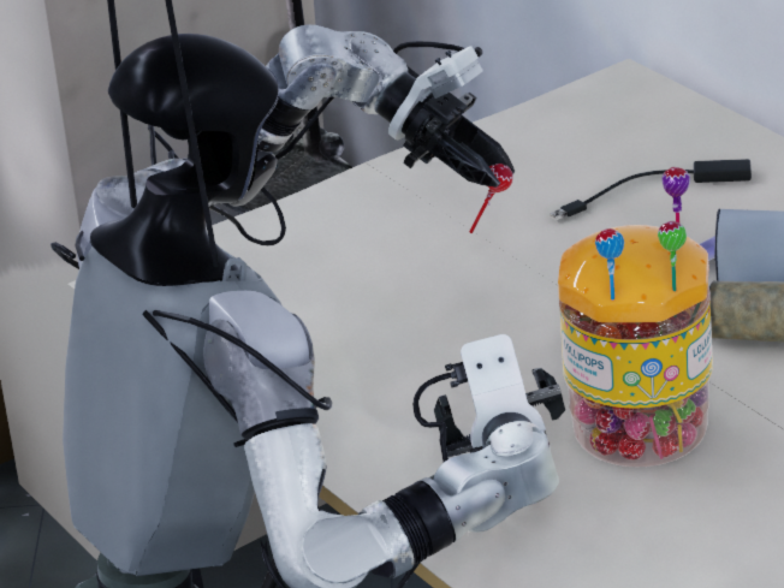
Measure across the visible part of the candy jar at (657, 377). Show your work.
Actual size ≈ 14.1 cm
Edges: (566, 383), (711, 374)
Size in pixels = sqrt((711 - 566)^2 + (383 - 374)^2) = 145 px
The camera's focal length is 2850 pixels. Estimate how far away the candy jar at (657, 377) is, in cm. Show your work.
Distance = focal length * actual size / size in pixels = 2850 * 14.1 / 145 = 277.1 cm
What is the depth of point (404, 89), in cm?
274.0
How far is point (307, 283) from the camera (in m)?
3.103
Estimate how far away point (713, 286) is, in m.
2.939
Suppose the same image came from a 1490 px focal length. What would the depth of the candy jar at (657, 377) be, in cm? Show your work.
Distance = focal length * actual size / size in pixels = 1490 * 14.1 / 145 = 144.9 cm
